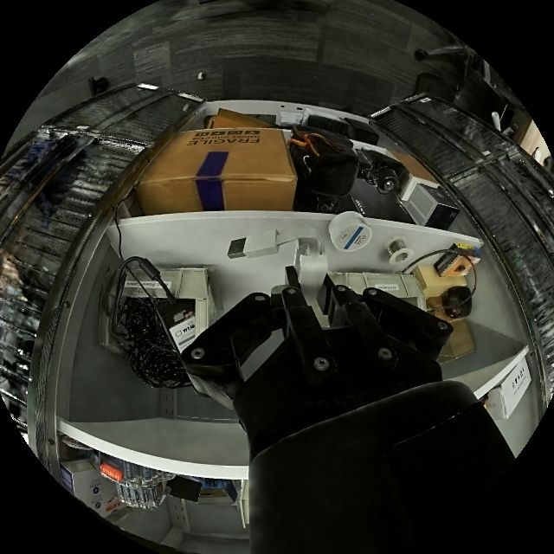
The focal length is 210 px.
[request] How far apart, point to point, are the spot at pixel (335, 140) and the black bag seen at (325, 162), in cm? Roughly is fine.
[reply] 16 cm or so.
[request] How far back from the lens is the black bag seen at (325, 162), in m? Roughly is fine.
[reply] About 0.40 m.
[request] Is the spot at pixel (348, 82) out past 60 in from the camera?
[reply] no
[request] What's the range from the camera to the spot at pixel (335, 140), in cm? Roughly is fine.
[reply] Depth: 48 cm.
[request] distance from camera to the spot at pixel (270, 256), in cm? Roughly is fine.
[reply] Close to 37 cm.
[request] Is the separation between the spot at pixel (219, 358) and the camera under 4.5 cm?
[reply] no
